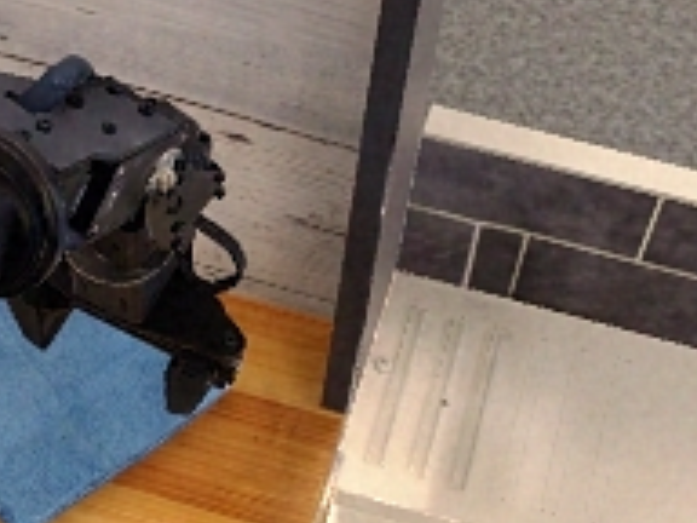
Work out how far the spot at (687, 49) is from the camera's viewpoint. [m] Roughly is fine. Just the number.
1.8

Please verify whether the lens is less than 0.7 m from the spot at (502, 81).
no

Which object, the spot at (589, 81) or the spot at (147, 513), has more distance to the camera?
spot at (589, 81)

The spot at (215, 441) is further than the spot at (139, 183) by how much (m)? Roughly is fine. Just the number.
0.2

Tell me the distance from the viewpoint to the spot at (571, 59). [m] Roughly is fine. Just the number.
1.8

